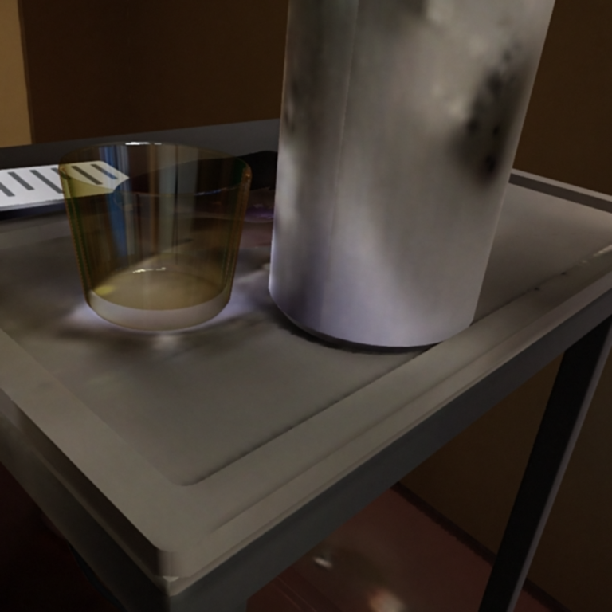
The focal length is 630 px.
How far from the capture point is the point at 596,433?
734mm

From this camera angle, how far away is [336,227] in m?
0.224

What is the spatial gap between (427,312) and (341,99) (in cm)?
8.3

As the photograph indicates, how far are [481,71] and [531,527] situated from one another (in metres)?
0.449

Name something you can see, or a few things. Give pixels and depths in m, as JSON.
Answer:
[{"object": "drinking glass", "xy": [163, 229], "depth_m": 0.220}]

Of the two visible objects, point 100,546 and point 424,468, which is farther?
point 424,468

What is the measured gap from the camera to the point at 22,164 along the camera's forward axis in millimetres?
437

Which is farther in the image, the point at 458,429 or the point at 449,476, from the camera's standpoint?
the point at 449,476

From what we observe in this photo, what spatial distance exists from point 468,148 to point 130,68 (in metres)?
1.248

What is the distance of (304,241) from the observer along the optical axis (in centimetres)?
23.5

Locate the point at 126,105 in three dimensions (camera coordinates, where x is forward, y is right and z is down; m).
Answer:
(1.352, -0.383, -0.427)

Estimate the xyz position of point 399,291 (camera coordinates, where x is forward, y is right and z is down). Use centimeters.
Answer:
(22.9, 3.4, -0.5)

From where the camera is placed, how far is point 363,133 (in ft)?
0.677

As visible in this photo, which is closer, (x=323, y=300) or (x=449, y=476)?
(x=323, y=300)

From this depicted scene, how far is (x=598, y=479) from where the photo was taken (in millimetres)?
748

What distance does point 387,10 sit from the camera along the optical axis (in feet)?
0.619

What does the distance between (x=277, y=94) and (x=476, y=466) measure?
631 mm

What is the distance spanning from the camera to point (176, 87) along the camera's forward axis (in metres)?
1.195
